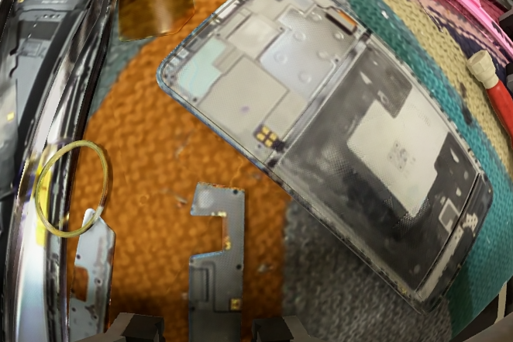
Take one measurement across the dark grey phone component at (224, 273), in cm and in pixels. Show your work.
Physical size: about 1.7 cm
Edge pixels: (189, 272), (243, 274)
Apparent size = sqrt((243 - 189)^2 + (274 - 272)^2) = 54 px
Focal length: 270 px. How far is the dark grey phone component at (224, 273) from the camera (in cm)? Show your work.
Distance from the camera = focal length * physical size / apparent size = 270 * 1.7 / 54 = 8.5 cm
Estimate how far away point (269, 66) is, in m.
0.085
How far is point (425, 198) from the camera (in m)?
0.085
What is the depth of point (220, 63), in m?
0.085
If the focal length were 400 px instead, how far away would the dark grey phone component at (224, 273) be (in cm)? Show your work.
Distance from the camera = focal length * physical size / apparent size = 400 * 1.7 / 54 = 12.6 cm
